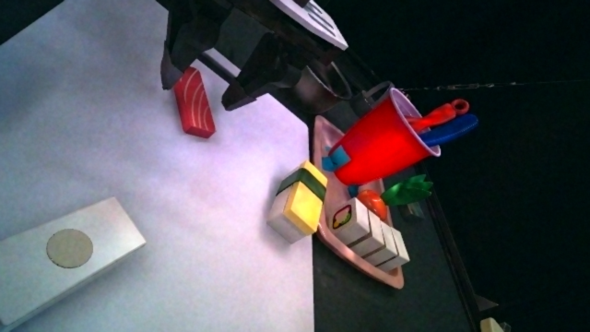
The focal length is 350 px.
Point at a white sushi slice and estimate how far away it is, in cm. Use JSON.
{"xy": [353, 223], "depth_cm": 35.1}
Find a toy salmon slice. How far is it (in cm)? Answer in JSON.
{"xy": [193, 112], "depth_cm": 29.5}
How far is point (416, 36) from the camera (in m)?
0.844
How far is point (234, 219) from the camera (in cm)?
28.0
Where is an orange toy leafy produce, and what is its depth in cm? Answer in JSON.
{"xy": [378, 202], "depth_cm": 42.1}
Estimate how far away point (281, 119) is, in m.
0.429
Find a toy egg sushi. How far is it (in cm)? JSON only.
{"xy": [309, 194], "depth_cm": 31.6}
